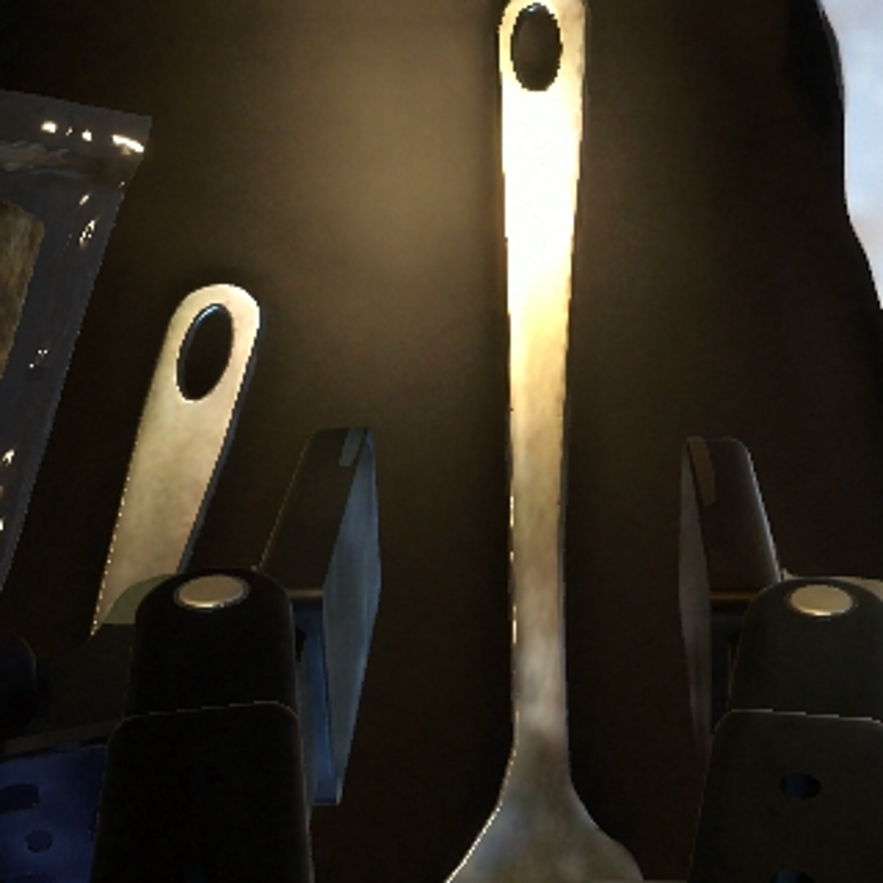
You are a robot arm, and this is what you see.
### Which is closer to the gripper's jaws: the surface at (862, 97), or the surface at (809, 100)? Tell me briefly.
the surface at (862, 97)

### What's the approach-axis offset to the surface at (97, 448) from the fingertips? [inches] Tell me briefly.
Still 4.7 inches.

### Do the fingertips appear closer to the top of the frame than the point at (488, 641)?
Yes.

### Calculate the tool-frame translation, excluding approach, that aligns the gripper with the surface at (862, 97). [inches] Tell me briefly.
Shift 2.2 inches right and 1.0 inches up.

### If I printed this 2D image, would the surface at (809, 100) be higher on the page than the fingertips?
Yes.

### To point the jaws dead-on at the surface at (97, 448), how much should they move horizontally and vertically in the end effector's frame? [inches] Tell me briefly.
You'd move 3.3 inches left and 1.6 inches down.

